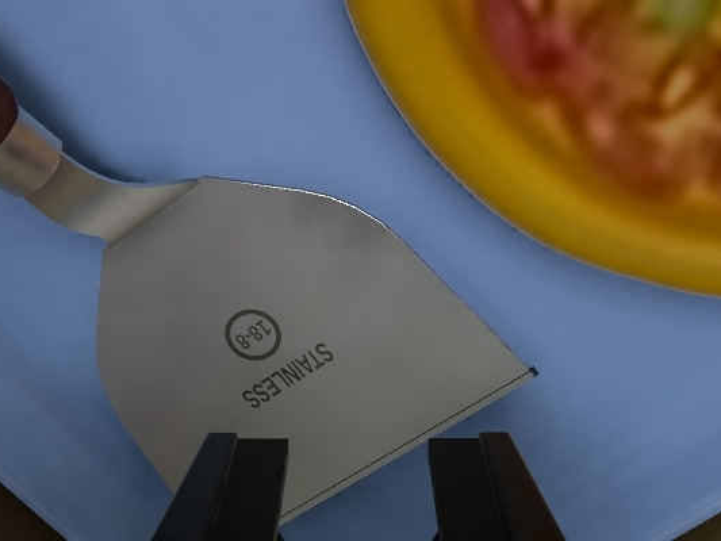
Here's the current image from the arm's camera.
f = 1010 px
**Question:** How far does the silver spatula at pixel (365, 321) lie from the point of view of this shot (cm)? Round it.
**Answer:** The camera is 22cm from the silver spatula at pixel (365, 321).

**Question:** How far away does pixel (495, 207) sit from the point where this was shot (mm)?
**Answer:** It's roughly 201mm from the lens.

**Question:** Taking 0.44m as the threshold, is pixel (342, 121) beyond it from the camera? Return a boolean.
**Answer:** False

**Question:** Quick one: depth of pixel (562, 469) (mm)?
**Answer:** Maybe 238mm.

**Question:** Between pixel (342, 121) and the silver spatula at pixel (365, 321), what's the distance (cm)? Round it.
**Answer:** Roughly 4cm in a straight line.

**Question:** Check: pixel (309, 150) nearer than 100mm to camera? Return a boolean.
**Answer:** False

